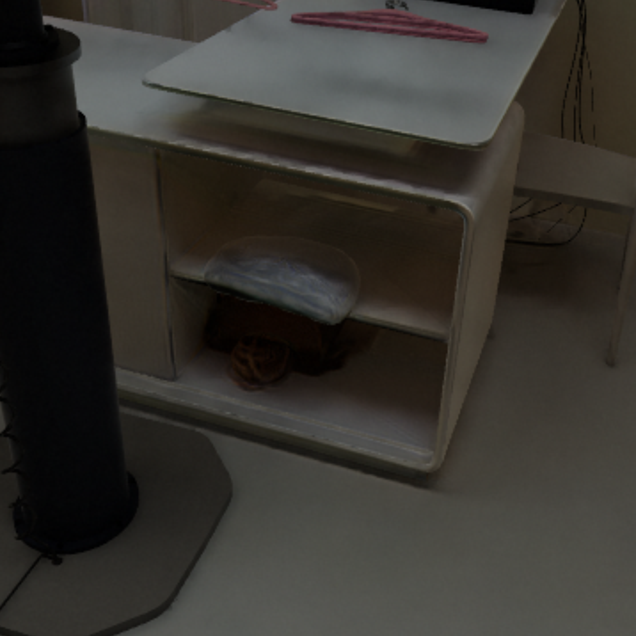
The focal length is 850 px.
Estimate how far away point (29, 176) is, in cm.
112.5
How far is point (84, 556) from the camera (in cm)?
145.3
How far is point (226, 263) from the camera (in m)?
1.58
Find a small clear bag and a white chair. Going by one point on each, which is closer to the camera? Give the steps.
Small clear bag: pixel (290, 276), depth ≈ 154.9 cm
White chair: pixel (601, 173), depth ≈ 205.4 cm
Comparison: 154.9 < 205.4
Answer: small clear bag
